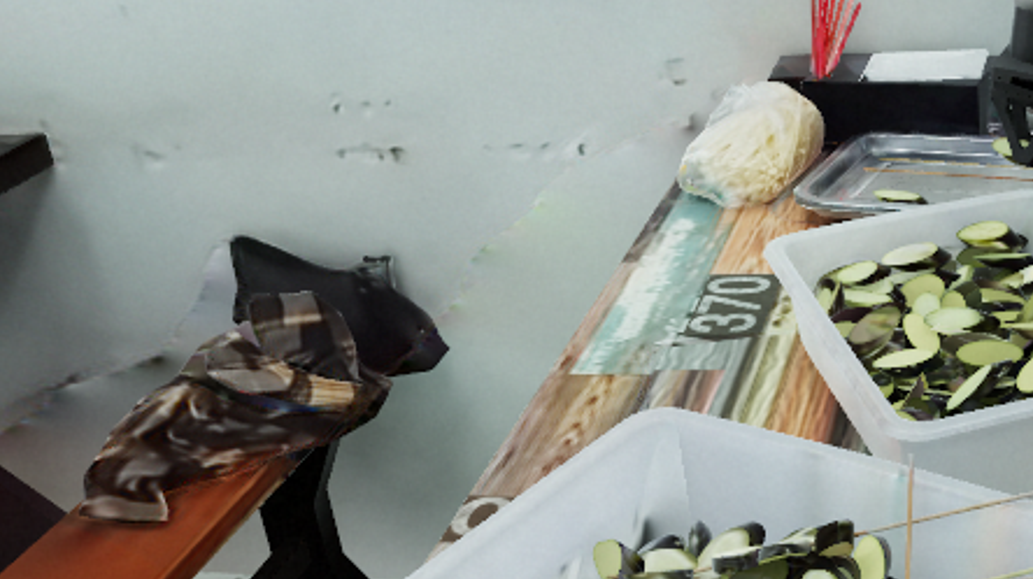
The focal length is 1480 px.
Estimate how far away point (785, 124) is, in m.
1.505
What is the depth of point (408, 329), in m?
1.922
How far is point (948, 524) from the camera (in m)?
0.818
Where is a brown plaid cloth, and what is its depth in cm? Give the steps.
Position in the image: (315, 389)
Edges: (86, 471), (353, 337)
Span in the image = √((353 - 86)² + (471 - 337)²) = 299 px
True span ≈ 33.7 cm
Depth = focal length · true span / span in the image = 1480 · 33.7 / 299 = 166.8 cm
